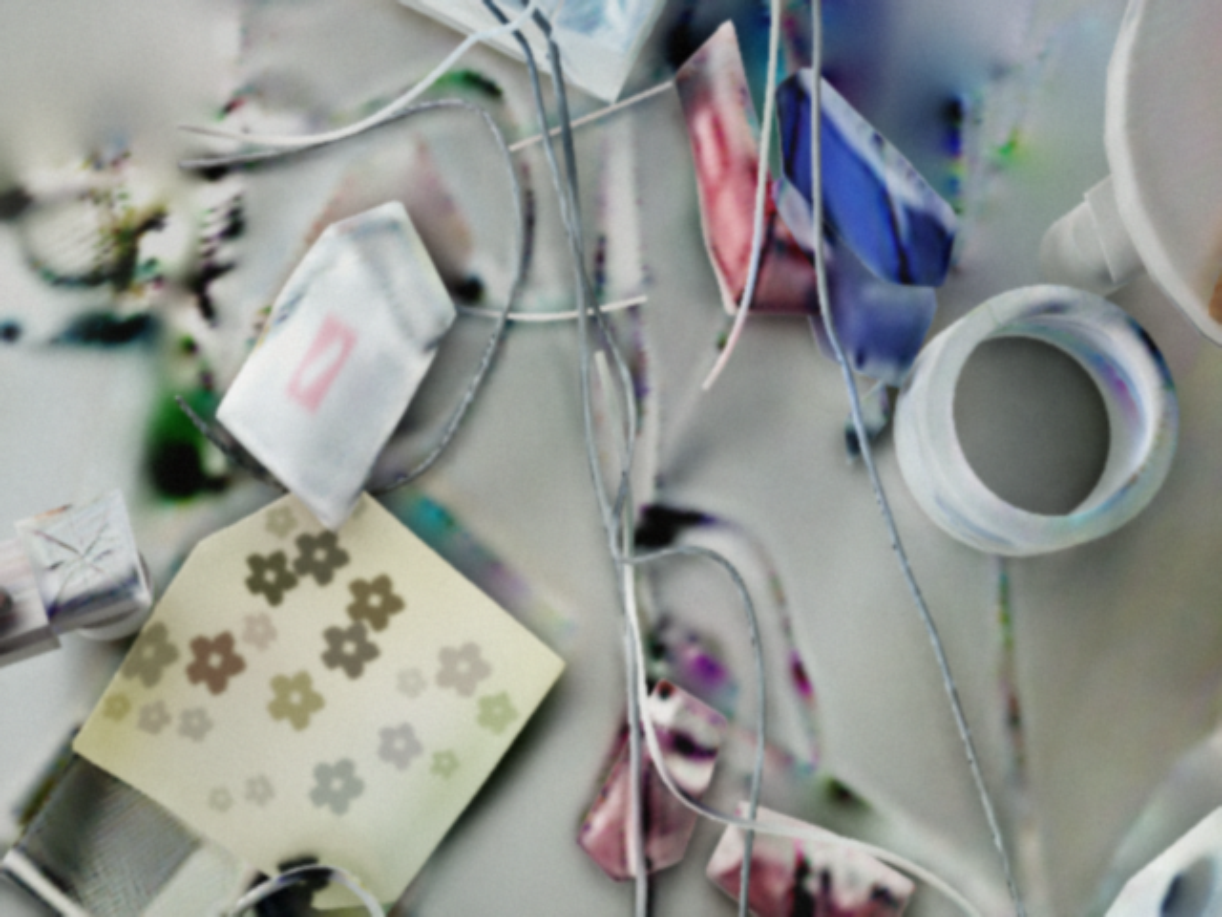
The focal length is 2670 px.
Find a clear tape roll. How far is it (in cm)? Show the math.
Pixel: (1148, 455)
Edges: (899, 465), (1170, 375)
Apparent size = sqrt((1170 - 899)^2 + (465 - 375)^2) = 286 px
Actual size ≈ 11.0 cm
Distance from the camera = focal length * actual size / apparent size = 2670 * 11.0 / 286 = 102.7 cm
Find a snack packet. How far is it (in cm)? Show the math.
Pixel: (695, 751)
Edges: (666, 763), (704, 703)
Apparent size = sqrt((704 - 666)^2 + (763 - 703)^2) = 71 px
Actual size ≈ 2.8 cm
Distance from the camera = focal length * actual size / apparent size = 2670 * 2.8 / 71 = 105.3 cm
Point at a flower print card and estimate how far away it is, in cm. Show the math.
Pixel: (308, 713)
Edges: (168, 586), (477, 792)
Apparent size = sqrt((477 - 168)^2 + (792 - 586)^2) = 371 px
Actual size ≈ 14.1 cm
Distance from the camera = focal length * actual size / apparent size = 2670 * 14.1 / 371 = 101.5 cm
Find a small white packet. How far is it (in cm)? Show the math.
Pixel: (365, 360)
Edges: (276, 477), (412, 225)
Apparent size = sqrt((412 - 276)^2 + (477 - 225)^2) = 286 px
Actual size ≈ 11.1 cm
Distance from the camera = focal length * actual size / apparent size = 2670 * 11.1 / 286 = 103.6 cm
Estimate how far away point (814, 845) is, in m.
1.030
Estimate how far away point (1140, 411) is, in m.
1.035
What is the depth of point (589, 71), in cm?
101.4
